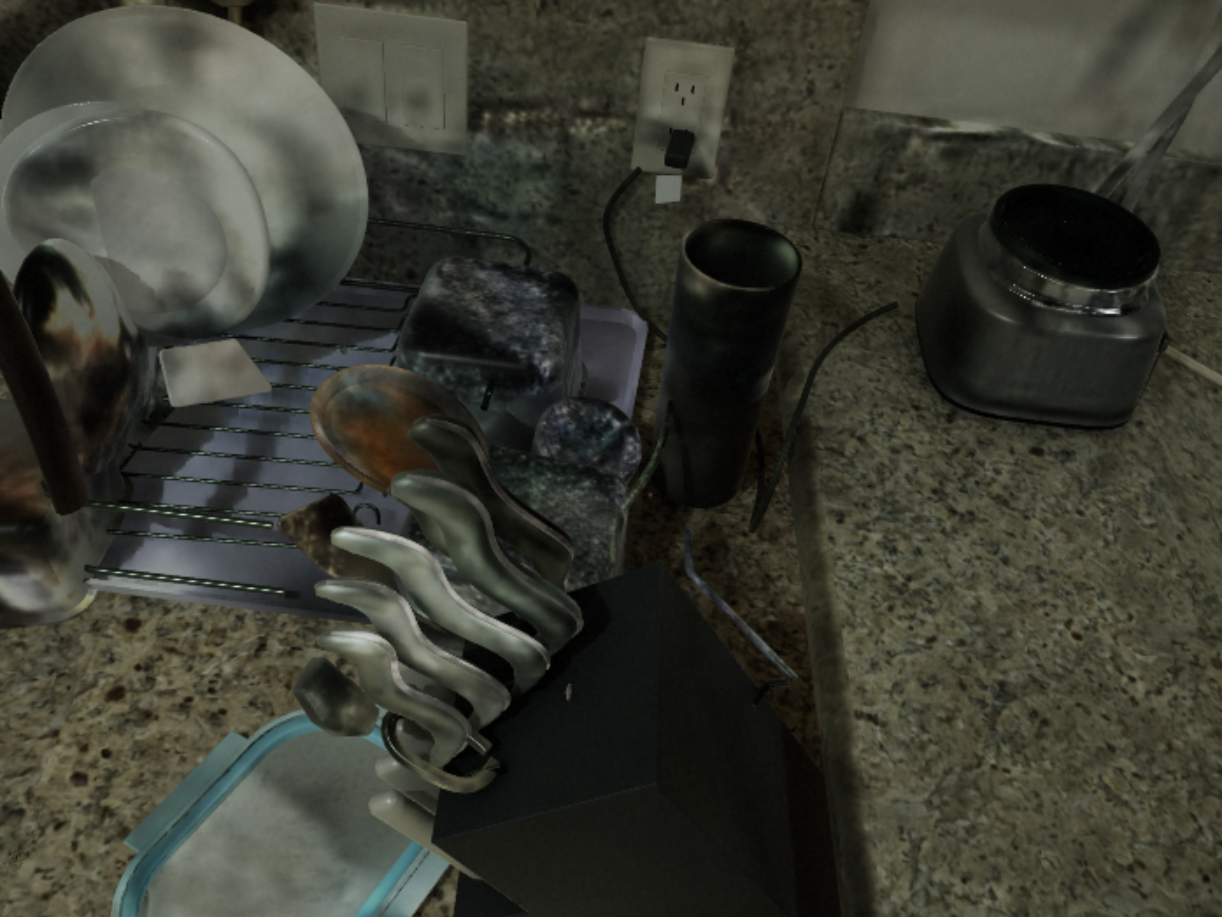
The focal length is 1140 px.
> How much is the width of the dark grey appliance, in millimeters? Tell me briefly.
Around 182 mm across.
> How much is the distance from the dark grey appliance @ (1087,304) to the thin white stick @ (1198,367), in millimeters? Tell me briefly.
Somewhere around 188 mm.
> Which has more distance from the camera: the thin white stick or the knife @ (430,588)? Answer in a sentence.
The thin white stick is further.
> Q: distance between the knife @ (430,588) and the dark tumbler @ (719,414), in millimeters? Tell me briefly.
~374 mm
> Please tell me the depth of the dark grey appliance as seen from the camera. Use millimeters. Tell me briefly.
798 mm from the camera.
